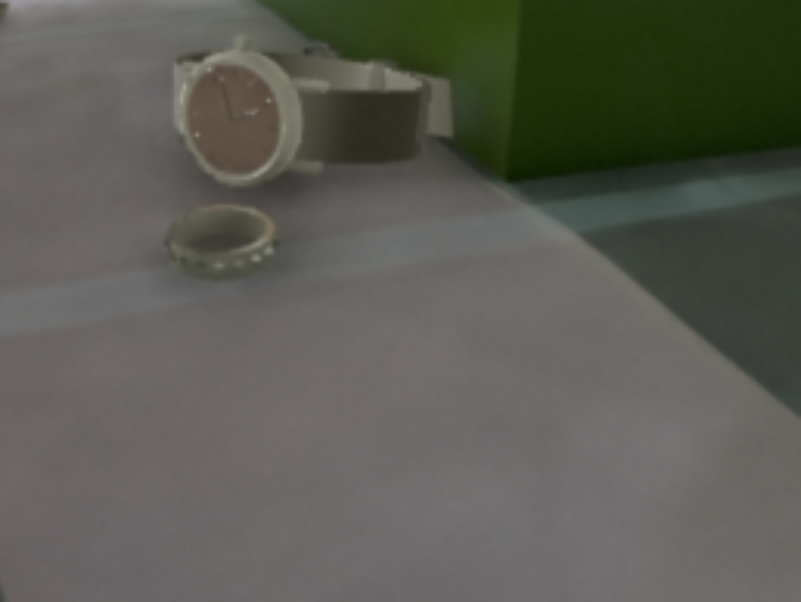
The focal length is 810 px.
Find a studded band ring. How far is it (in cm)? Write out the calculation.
Pixel: (206, 224)
Edge pixels: (165, 243), (278, 243)
Size in pixels = 278 − 165 = 113 px
Physical size ≈ 2.1 cm
Distance = focal length × physical size / size in pixels = 810 × 2.1 / 113 = 15.1 cm
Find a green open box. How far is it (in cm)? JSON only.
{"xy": [516, 13], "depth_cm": 16.7}
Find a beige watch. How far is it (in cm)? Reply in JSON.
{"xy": [277, 103], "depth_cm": 16.6}
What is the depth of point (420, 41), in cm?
21.2
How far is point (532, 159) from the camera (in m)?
0.186
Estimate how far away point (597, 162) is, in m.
0.194
